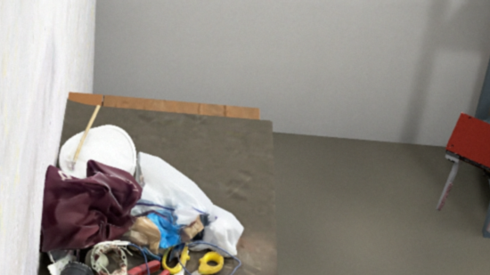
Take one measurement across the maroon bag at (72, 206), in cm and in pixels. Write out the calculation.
True span ≈ 17.1 cm
Edges: (42, 204), (130, 210)
Span in pixels = sqrt((130 - 42)^2 + (210 - 204)^2) = 88 px
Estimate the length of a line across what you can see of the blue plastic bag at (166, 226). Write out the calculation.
True span ≈ 9.8 cm
Edges: (159, 210), (178, 255)
Span in pixels = sqrt((178 - 159)^2 + (255 - 210)^2) = 49 px
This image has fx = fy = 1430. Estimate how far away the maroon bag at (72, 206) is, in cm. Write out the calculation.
Depth = focal length * true span / span in pixels = 1430 * 17.1 / 88 = 277.9 cm
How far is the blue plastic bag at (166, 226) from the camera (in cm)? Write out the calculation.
Depth = focal length * true span / span in pixels = 1430 * 9.8 / 49 = 286.0 cm
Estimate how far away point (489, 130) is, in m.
2.603
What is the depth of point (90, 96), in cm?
316.3
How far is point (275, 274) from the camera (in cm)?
274.9
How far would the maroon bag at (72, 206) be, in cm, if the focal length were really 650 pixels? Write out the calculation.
Depth = focal length * true span / span in pixels = 650 * 17.1 / 88 = 126.3 cm
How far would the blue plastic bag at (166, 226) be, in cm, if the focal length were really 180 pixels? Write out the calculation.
Depth = focal length * true span / span in pixels = 180 * 9.8 / 49 = 36.0 cm
